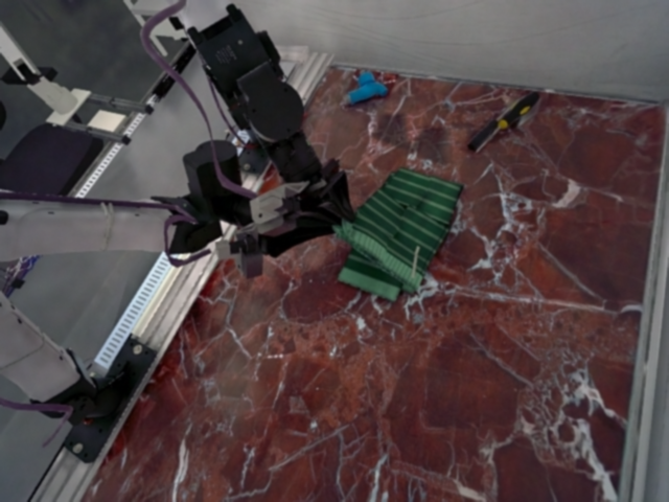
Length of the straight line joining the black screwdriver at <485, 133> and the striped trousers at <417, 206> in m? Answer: 0.208 m.
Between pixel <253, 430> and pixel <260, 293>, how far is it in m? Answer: 0.230 m.
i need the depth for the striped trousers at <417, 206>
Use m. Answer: 0.611 m.
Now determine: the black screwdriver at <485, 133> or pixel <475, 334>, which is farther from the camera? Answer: The black screwdriver at <485, 133>.
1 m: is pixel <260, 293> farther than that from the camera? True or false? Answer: False.
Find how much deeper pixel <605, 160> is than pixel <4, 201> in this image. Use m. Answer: 0.267 m.
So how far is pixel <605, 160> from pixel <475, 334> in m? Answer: 0.396 m.
